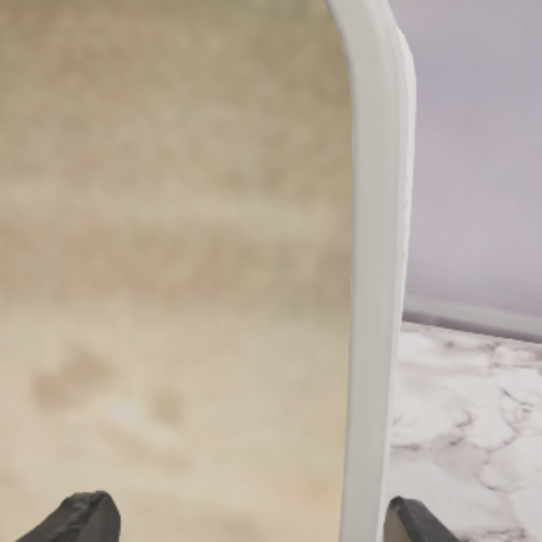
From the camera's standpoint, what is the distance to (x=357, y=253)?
0.167 m

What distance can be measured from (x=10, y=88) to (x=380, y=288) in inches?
11.11

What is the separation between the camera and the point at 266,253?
38.1 cm

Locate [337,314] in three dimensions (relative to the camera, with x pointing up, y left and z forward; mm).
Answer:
(-22, -32, 380)

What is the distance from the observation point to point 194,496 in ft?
1.407

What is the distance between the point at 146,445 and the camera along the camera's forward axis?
428 mm

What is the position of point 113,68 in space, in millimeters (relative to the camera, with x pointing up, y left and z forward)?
(89, 70, 378)

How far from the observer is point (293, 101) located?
360mm

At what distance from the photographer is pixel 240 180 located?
0.375m

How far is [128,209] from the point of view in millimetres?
394

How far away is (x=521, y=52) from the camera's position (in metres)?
0.550

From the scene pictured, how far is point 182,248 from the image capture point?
0.392 metres

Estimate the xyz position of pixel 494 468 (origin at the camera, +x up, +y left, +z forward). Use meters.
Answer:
(-0.143, -0.163, 0.552)
